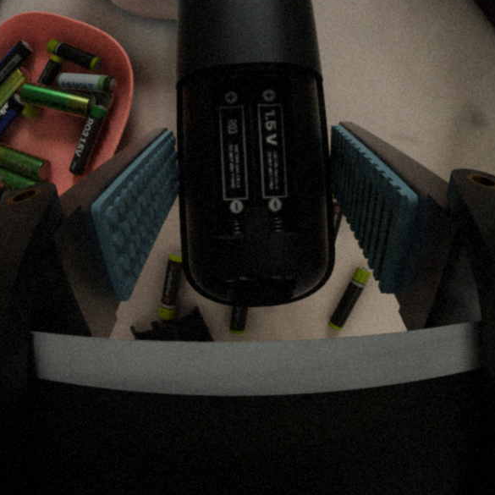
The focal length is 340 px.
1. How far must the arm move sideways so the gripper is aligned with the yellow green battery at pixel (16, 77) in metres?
0.154 metres to the left.
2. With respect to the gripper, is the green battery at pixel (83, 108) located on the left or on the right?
Left.
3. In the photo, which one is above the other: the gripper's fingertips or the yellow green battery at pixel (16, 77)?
The yellow green battery at pixel (16, 77).
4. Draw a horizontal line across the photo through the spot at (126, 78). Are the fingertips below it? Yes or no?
Yes.
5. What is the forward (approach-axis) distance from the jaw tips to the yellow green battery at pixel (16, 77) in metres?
Roughly 0.084 metres.
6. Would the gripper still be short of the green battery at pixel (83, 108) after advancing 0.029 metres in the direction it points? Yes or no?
Yes.
